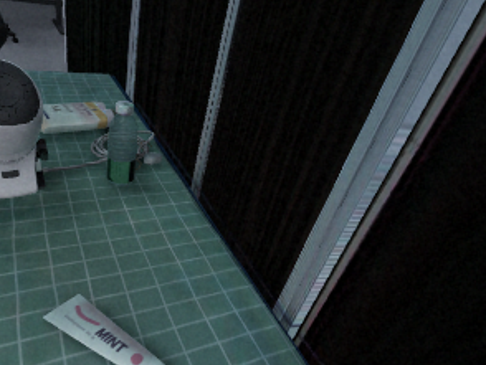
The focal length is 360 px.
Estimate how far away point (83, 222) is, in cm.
62.7
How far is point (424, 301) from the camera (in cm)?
62.6
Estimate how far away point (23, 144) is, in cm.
42.6
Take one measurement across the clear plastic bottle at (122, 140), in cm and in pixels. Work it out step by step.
Actual span ≈ 14.2 cm
Edges: (119, 184), (124, 115)
Span in pixels = √((124 - 119)² + (184 - 115)²) = 69 px
